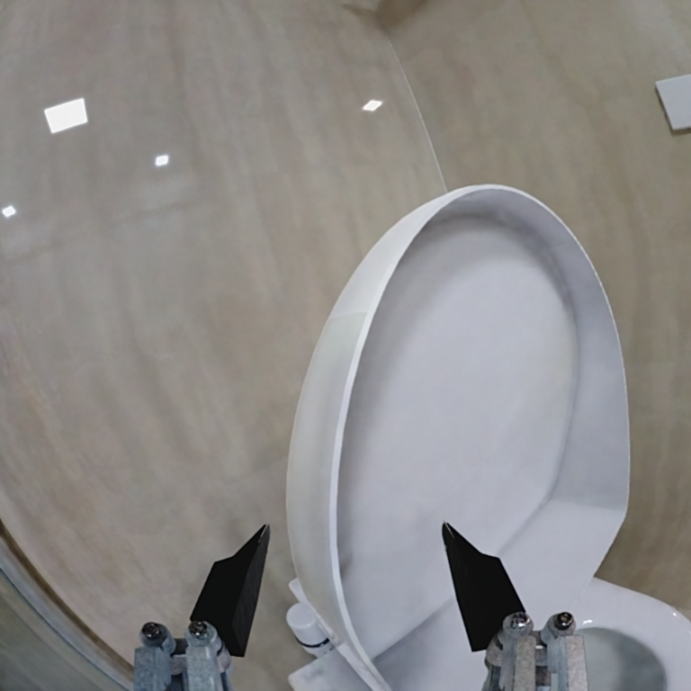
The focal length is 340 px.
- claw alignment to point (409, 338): 0.036 meters to the right; 0.067 meters up
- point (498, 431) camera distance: 0.288 meters
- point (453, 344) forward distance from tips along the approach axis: 0.115 meters
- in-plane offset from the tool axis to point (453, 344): 0.073 meters to the right; 0.060 meters up
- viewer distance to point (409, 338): 0.212 meters
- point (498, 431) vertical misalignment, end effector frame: 0.027 meters down
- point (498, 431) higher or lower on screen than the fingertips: higher
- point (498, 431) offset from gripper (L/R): 0.136 meters to the right
